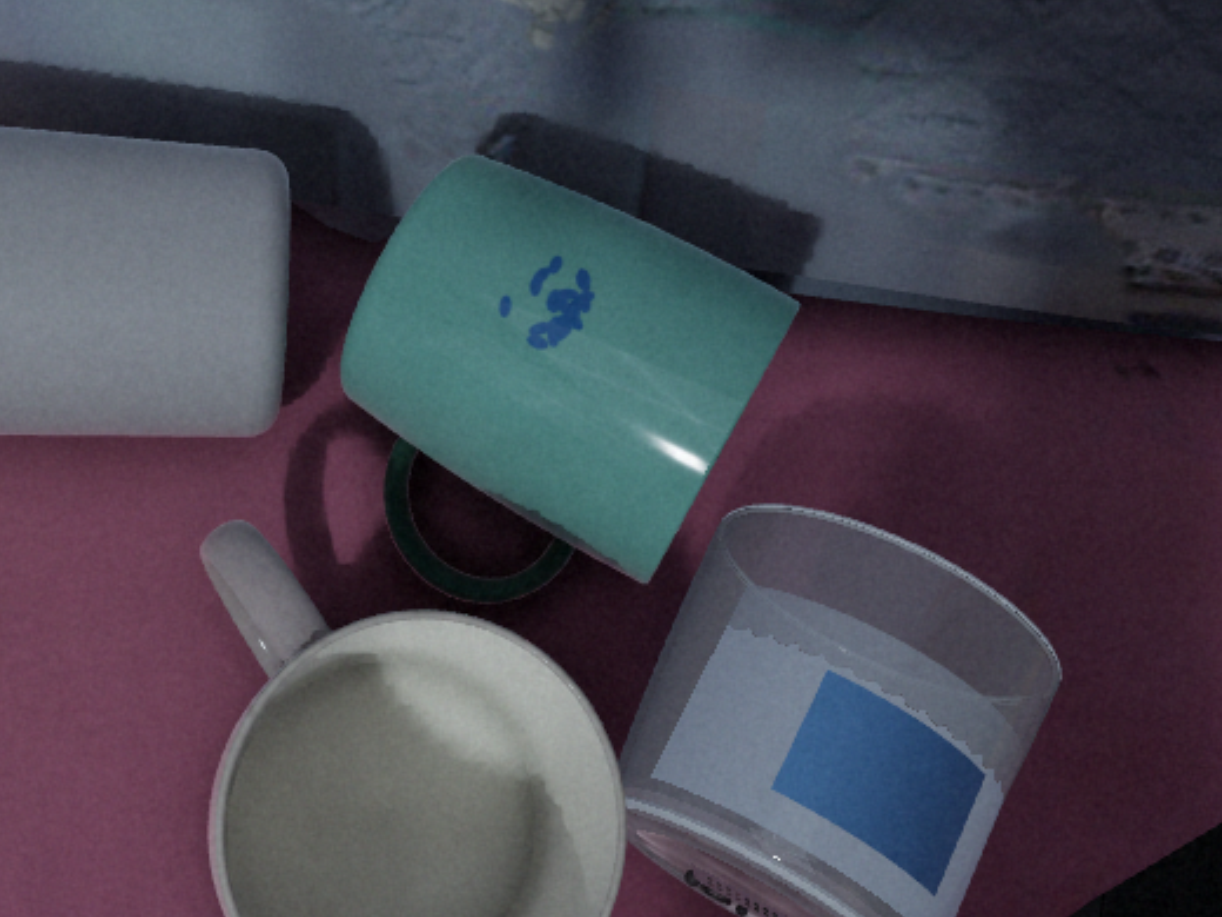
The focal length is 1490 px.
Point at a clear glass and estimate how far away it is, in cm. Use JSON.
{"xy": [828, 699], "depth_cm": 32.9}
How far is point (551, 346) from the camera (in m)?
0.34
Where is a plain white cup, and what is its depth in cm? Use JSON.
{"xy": [151, 262], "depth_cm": 34.8}
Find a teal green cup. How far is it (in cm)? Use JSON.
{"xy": [586, 436], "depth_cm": 34.0}
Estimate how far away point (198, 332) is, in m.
0.35
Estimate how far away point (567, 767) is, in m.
0.35
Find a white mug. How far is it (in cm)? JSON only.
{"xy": [377, 758], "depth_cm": 38.0}
